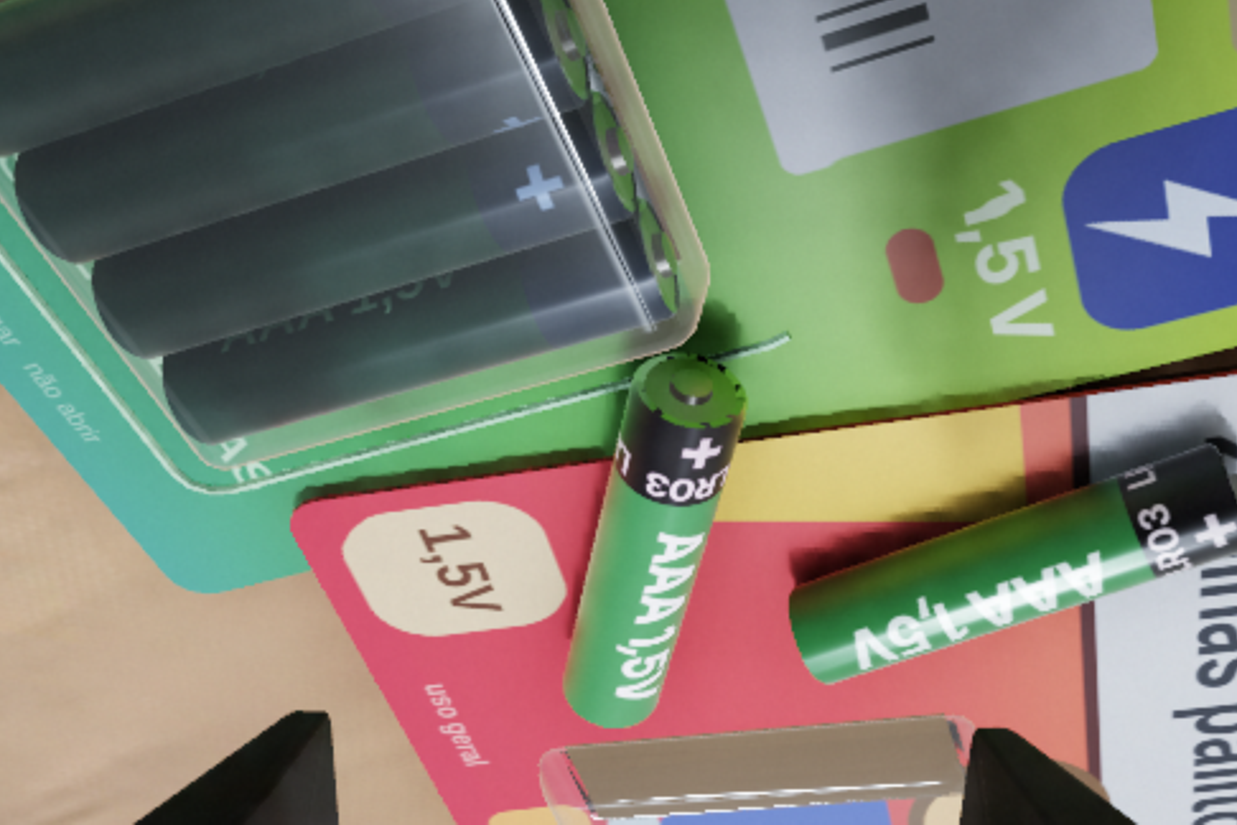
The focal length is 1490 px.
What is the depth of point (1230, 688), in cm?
16.5
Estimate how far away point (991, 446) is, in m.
0.140
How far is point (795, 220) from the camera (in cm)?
12.5
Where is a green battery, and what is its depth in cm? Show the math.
Position in the image: (673, 515)
Endpoints: (598, 524), (702, 556)
Span in the image = √((702 - 598)² + (556 - 524)²) = 109 px
Physical span ≈ 1.0 cm
Distance = focal length × physical span / span in the image = 1490 × 1.0 / 109 = 13.7 cm
